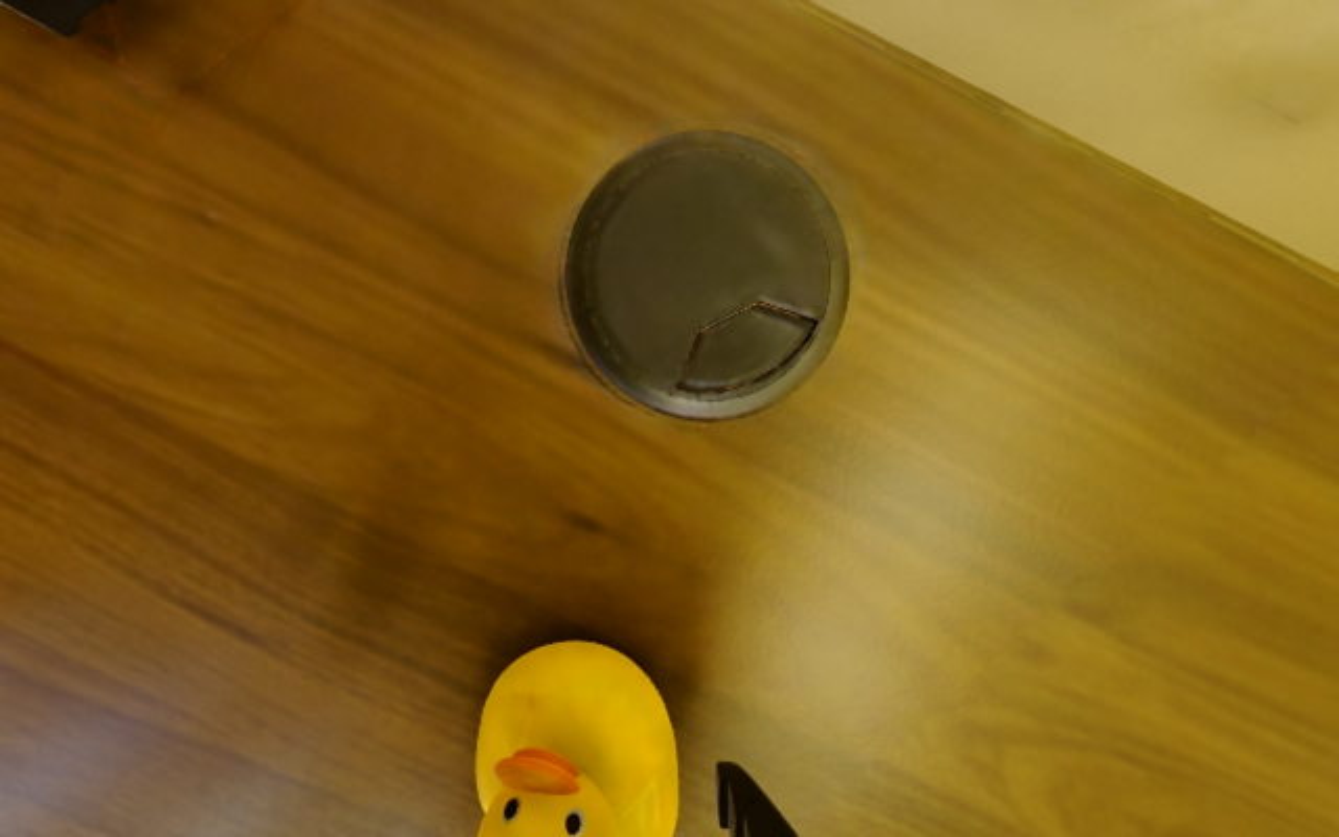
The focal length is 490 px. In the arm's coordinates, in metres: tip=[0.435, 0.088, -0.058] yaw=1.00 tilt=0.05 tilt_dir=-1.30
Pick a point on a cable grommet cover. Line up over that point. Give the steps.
Cable grommet cover: pixel (785, 250)
Going straight down, the gripper lands at: (661, 731)
Gap right in the image ≈ 0.031 m
Gap up in the image ≈ 0.124 m
Image right, in the arm's axes = (cos(yaw), sin(yaw)) = (cos(1.00), sin(1.00)) = (0.540, 0.841)
Image up, in the arm's axes = (-sin(yaw), cos(yaw)) = (-0.841, 0.540)
Move = gap right * image right + gap up * image up = 0.031 * (0.540, 0.841) + 0.124 * (-0.841, 0.540) = (-0.088, 0.093) m
New position = tip + move = (0.435, 0.088) + (-0.088, 0.093) = (0.347, 0.181) m
Distance to move = sqrt((-0.088)^2 + 0.093^2) = 0.128 m
Lined up to begin with (within 0.02 m)? 0.128 >= 0.02, so no
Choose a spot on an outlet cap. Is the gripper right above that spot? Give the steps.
Outlet cap: pixel (777, 335)
Going straight down, the gripper lands at: (661, 731)
Gap right in the image ≈ 0.029 m
Gap up in the image ≈ 0.103 m
Image right, in the arm's axes = (cos(yaw), sin(yaw)) = (cos(1.00), sin(1.00)) = (0.540, 0.841)
Image up, in the arm's axes = (-sin(yaw), cos(yaw)) = (-0.841, 0.540)
Move = gap right * image right + gap up * image up = 0.029 * (0.540, 0.841) + 0.103 * (-0.841, 0.540) = (-0.071, 0.080) m
New position = tip + move = (0.435, 0.088) + (-0.071, 0.080) = (0.364, 0.168) m
Distance to move = sqrt((-0.071)^2 + 0.080^2) = 0.107 m
Lined up (within 0.02 m)? 0.107 >= 0.02, so no
